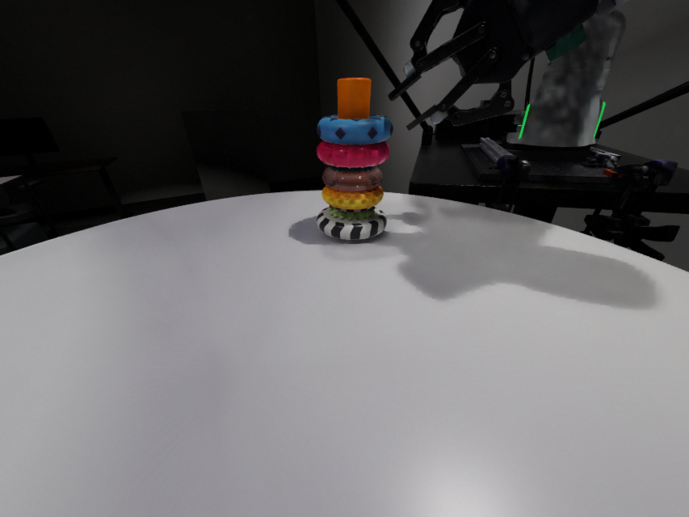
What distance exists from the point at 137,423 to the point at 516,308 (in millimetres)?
309

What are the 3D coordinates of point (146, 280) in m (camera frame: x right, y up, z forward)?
(-0.230, -0.026, 0.306)

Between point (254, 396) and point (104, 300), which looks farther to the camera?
point (104, 300)

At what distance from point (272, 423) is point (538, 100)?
31.59 inches

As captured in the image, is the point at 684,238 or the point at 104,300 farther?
the point at 684,238

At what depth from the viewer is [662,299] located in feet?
0.852

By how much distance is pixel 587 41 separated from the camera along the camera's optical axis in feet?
1.729

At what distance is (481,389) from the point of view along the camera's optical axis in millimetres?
185

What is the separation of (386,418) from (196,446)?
115 millimetres

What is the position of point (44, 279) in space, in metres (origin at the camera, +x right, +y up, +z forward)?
(-0.360, -0.026, 0.313)

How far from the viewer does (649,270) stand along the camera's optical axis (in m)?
0.301

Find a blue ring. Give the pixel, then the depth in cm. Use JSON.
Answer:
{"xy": [338, 128], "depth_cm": 30.7}

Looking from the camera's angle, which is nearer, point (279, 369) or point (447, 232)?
point (279, 369)

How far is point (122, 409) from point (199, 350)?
57mm

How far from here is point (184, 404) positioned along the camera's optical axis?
17.9 cm

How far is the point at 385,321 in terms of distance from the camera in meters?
0.241

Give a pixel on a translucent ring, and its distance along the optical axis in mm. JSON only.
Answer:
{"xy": [354, 183], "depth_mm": 341}

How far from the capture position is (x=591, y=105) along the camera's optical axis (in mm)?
577

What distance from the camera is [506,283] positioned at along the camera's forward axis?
286 millimetres
